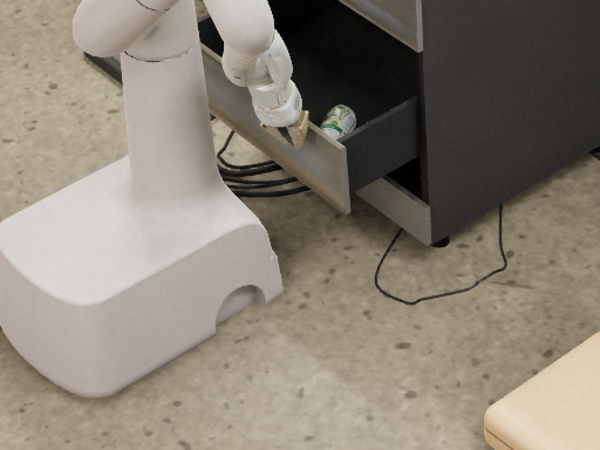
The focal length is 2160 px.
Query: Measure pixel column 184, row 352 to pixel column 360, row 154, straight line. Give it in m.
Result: 0.55 metres
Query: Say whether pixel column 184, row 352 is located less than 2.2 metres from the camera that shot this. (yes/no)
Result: No
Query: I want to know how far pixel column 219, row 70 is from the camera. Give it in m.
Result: 4.44 metres
